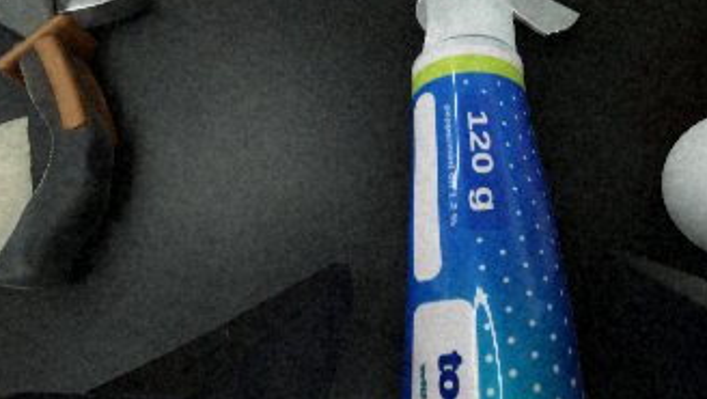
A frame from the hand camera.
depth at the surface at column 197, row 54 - 6.6 inches.
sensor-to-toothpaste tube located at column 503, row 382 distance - 3.2 inches.
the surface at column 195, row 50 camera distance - 6.7 inches.
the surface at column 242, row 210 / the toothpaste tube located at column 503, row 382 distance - 3.6 inches.
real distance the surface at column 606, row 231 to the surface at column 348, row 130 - 3.4 inches.
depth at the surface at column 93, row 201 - 5.6 inches.
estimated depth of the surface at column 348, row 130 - 5.6 inches.
